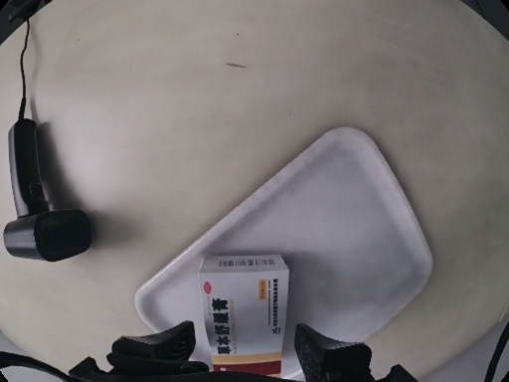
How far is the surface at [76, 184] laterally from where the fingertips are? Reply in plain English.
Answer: Taken left-right from the claw, the surface at [76, 184] is located 16.6 centimeters to the left.
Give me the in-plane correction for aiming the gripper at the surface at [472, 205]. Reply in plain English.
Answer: The horizontal and vertical correction to target the surface at [472, 205] is 28.3 centimeters to the right and 9.6 centimeters up.
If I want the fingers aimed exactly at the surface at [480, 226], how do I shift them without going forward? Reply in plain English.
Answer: The lateral and vertical move bringing the gripper in line with the surface at [480, 226] is 31.9 centimeters to the right and 6.6 centimeters up.
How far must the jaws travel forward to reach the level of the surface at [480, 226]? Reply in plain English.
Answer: The along-axis distance from the fingertips to the surface at [480, 226] works out to 2.9 centimeters.
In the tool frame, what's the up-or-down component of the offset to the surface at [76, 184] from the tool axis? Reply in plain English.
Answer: On the wrist cam picture, the surface at [76, 184] is away from where the fingers aim, vertically, by 11.8 centimeters up.
